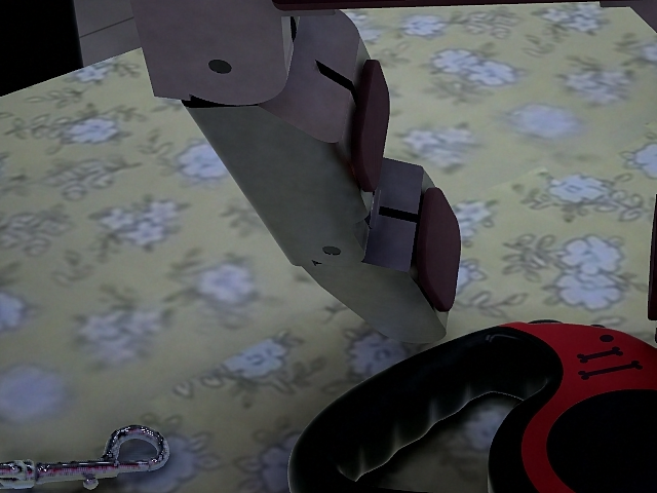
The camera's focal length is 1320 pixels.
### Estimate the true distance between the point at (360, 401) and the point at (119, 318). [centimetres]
Approx. 10.4cm.

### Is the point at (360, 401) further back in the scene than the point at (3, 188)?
No.

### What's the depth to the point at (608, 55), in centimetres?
Approx. 55.3cm.

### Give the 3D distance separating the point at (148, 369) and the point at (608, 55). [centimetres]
Approx. 25.7cm.

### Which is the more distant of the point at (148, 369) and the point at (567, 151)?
The point at (567, 151).

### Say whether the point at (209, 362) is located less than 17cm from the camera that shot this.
No.

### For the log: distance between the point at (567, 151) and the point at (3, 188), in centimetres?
Approx. 20.9cm.

